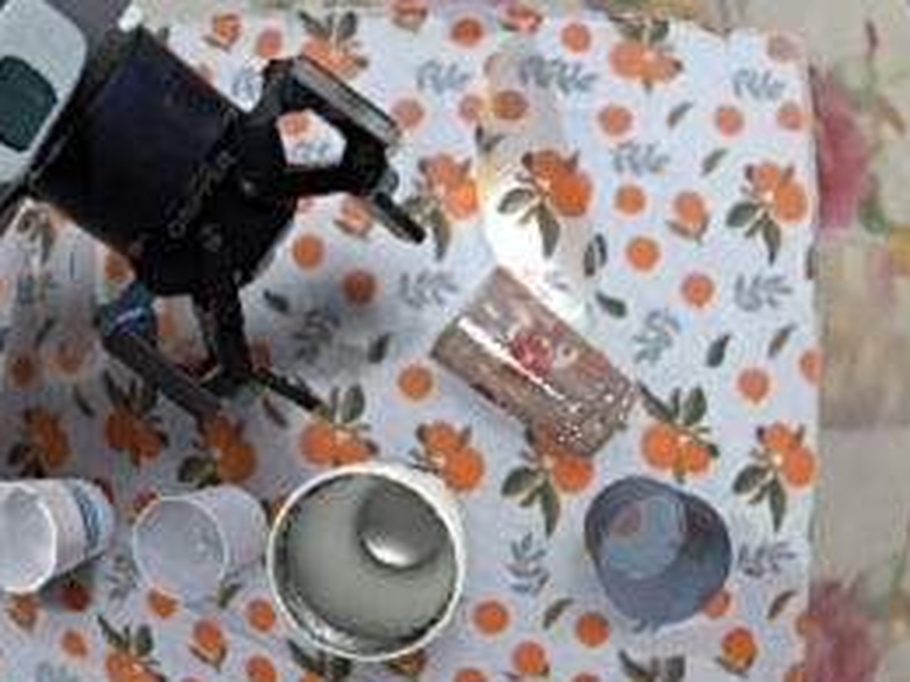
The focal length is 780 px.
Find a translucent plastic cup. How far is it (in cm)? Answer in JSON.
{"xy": [236, 536], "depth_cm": 39.8}
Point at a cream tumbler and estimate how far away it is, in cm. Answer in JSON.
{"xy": [369, 522], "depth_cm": 44.7}
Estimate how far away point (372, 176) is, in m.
0.326
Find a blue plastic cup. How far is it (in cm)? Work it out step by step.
Position in the image: (666, 561)
Endpoints: (609, 594), (703, 500)
Span in the image = sqrt((703 - 609)^2 + (594 - 500)^2) = 133 px
Physical span ≈ 7.2 cm
Depth = focal length * physical span / span in the image = 780 * 7.2 / 133 = 42.2 cm
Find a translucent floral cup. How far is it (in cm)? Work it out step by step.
Position in the image: (495, 361)
Endpoints: (460, 308), (619, 427)
Span in the image = sqrt((619 - 460)^2 + (427 - 308)^2) = 199 px
Physical span ≈ 10.5 cm
Depth = focal length * physical span / span in the image = 780 * 10.5 / 199 = 41.2 cm
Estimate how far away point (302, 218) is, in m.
0.476
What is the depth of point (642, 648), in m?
0.449
